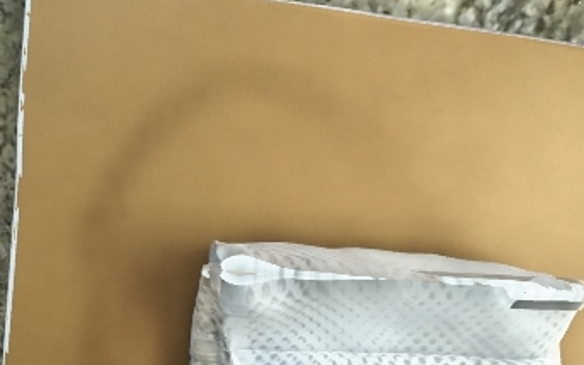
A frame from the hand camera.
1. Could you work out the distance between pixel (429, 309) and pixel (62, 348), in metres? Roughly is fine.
Roughly 0.19 metres.
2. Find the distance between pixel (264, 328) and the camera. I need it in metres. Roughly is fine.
Roughly 0.29 metres.
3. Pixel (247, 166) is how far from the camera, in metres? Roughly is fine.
Roughly 0.31 metres.
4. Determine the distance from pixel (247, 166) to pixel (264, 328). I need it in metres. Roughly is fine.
Roughly 0.08 metres.
